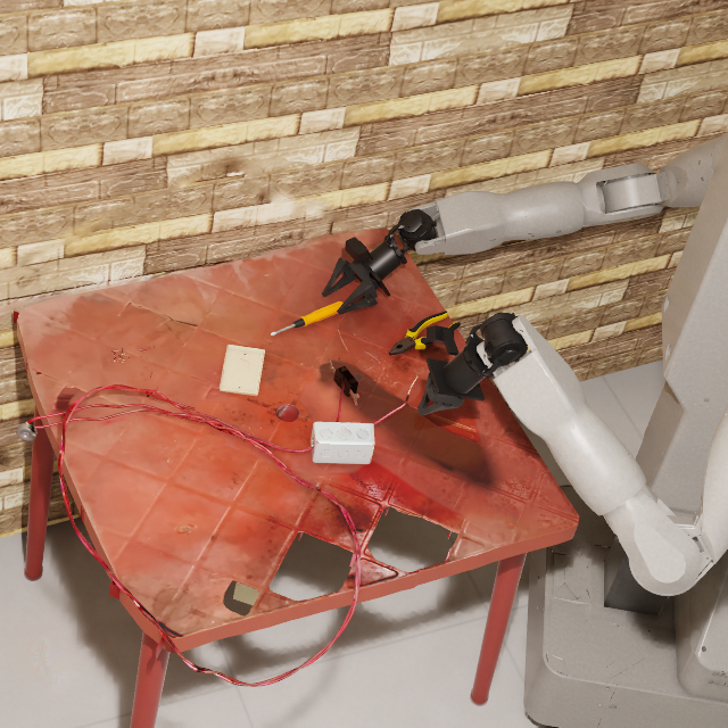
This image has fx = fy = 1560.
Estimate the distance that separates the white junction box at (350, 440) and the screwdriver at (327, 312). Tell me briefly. Just about 0.36 m.
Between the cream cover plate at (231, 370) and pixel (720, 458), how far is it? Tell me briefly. roughly 0.94 m
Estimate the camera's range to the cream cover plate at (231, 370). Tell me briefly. Somewhere near 2.89 m.
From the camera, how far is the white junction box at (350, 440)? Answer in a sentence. It's 2.74 m away.
